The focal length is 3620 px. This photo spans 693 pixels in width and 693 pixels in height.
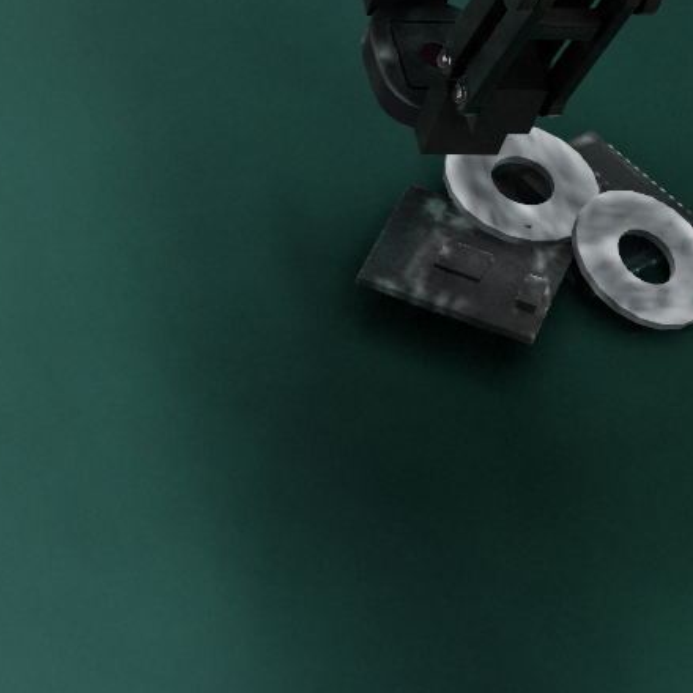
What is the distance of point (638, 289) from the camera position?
0.753m

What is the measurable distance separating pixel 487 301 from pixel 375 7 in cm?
8.1

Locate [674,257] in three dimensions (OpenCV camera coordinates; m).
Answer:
(0.069, -0.019, 0.764)

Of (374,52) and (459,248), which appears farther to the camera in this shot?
(459,248)

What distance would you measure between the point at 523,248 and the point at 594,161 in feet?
0.116

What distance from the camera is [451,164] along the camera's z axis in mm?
762

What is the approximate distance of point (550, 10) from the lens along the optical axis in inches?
24.03

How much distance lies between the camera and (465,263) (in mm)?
744

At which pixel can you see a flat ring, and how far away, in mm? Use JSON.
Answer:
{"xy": [610, 281], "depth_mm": 751}

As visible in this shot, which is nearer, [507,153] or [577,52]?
[577,52]

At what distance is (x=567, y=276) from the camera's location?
2.492 feet

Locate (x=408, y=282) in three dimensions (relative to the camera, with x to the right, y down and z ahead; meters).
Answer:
(0.013, -0.013, 0.736)

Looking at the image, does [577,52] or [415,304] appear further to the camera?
[415,304]

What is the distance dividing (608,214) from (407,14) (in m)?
0.100

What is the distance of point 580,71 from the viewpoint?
0.625 meters

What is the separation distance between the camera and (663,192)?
0.784 metres

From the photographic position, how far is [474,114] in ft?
2.081

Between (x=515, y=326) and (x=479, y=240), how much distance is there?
0.029 m
